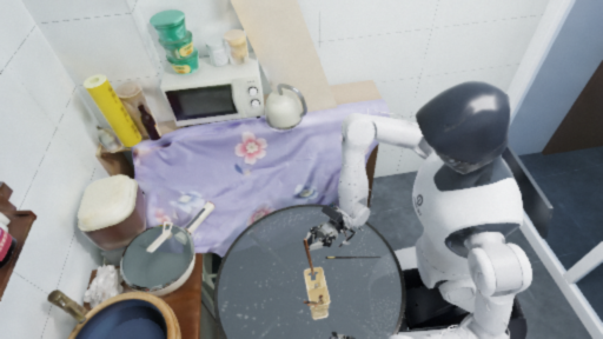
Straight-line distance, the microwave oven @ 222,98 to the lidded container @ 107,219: 0.7 meters.
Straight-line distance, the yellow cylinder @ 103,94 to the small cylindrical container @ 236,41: 0.6 meters.
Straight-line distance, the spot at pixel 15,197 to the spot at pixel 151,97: 0.8 meters.
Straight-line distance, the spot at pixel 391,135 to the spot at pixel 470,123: 0.4 meters.
